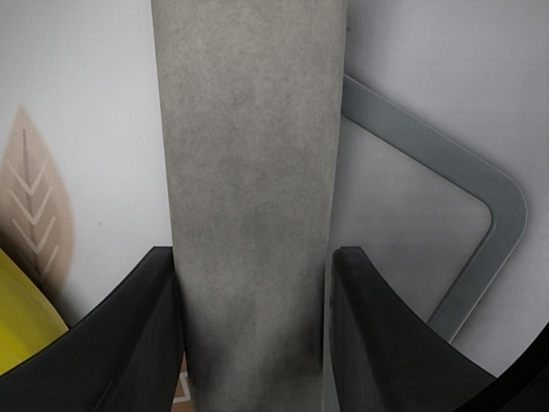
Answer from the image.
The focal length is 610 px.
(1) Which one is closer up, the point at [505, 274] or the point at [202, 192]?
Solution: the point at [202, 192]
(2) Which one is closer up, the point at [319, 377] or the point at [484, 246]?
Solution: the point at [319, 377]
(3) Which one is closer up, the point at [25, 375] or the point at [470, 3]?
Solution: the point at [25, 375]
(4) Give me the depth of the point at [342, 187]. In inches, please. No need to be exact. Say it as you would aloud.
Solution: seven inches
